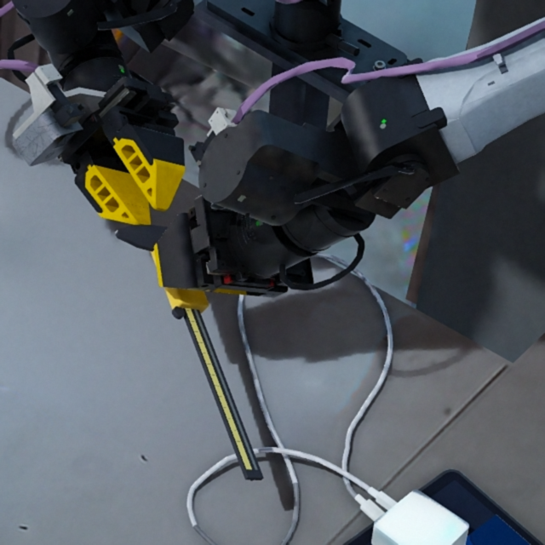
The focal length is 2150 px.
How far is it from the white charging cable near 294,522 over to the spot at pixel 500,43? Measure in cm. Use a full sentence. A straight line from the white charging cable near 294,522 to the spot at pixel 500,43 would be 42 centimeters long.
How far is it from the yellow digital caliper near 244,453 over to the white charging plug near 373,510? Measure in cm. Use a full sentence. A straight line from the yellow digital caliper near 244,453 to the white charging plug near 373,510 would be 12 centimeters long.
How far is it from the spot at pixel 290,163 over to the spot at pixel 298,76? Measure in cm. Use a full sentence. A straight line from the spot at pixel 290,163 to the spot at pixel 298,76 would be 53 centimeters long.
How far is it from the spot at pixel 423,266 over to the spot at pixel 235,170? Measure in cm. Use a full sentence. A straight line from the spot at pixel 423,266 to the spot at pixel 235,170 would be 135 centimeters long.
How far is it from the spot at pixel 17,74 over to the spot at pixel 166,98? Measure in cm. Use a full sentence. A straight line from the spot at pixel 17,74 to the spot at pixel 166,98 would be 12 centimeters long.
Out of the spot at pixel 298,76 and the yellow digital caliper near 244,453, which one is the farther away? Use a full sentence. Measured from the camera, the farther of the spot at pixel 298,76 and the yellow digital caliper near 244,453 is the spot at pixel 298,76.
